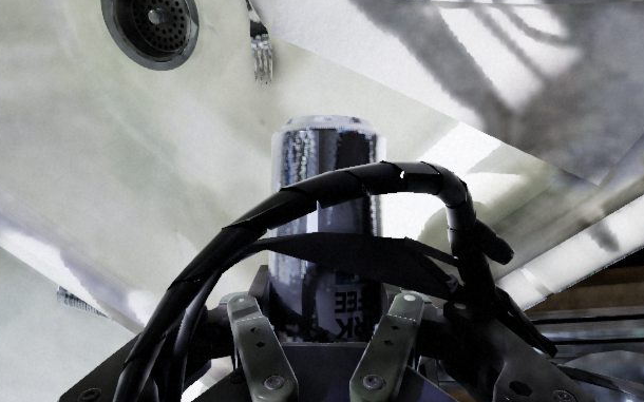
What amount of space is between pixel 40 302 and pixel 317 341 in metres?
0.71

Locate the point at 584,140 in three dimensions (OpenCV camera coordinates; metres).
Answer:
(0.125, -0.029, 0.170)

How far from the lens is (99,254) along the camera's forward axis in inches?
12.14

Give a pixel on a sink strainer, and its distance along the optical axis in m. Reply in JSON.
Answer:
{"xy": [159, 13], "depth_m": 0.392}

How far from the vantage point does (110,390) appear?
0.10m

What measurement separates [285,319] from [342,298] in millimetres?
28

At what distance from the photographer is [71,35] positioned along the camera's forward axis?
0.40 meters

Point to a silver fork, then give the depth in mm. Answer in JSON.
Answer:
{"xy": [259, 37], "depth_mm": 367}

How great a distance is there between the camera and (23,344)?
593mm

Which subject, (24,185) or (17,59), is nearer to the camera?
(24,185)

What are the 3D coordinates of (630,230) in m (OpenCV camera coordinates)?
(0.166, 0.016, 0.193)

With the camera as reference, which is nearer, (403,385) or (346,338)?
(403,385)

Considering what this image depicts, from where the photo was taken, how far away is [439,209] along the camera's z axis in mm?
265

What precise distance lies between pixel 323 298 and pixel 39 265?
284 mm

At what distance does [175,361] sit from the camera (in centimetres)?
11.8

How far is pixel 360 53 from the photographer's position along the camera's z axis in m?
0.18

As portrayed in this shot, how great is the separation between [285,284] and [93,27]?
40.3 cm

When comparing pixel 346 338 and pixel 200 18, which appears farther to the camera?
pixel 200 18

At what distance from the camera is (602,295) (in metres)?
0.45
